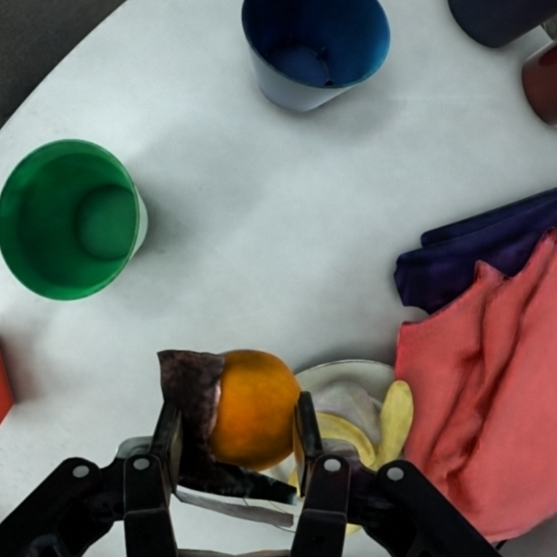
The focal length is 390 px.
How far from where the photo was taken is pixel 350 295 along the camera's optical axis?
0.27m

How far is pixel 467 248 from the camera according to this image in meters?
0.26

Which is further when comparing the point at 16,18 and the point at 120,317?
the point at 16,18

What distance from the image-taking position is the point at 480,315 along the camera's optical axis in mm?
252

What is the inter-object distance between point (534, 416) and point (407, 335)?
132 mm

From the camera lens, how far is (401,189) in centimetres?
26.5

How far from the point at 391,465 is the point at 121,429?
0.22 metres

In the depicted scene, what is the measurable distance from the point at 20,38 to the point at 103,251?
50.90 inches

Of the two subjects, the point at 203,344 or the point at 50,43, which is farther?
the point at 50,43

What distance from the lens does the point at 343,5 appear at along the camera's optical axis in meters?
0.19

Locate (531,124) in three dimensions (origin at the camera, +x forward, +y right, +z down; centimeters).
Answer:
(27.6, 22.7, -13.0)

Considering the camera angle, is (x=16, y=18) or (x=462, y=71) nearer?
(x=462, y=71)

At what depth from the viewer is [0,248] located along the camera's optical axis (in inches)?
6.25

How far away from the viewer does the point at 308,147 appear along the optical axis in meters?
0.25

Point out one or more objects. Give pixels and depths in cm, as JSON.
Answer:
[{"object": "pink folded cloth", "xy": [482, 405], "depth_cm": 24.8}, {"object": "orange toy food", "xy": [233, 399], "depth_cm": 13.0}, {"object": "blue cup", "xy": [346, 31], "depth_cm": 20.6}, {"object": "green cup", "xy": [59, 222], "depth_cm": 21.6}, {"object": "dark blue bottle", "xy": [495, 7], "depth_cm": 21.0}]

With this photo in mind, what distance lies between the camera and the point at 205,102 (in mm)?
240

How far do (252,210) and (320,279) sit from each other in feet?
0.21

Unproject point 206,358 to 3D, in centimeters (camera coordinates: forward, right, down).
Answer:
(13.6, -2.5, 2.9)
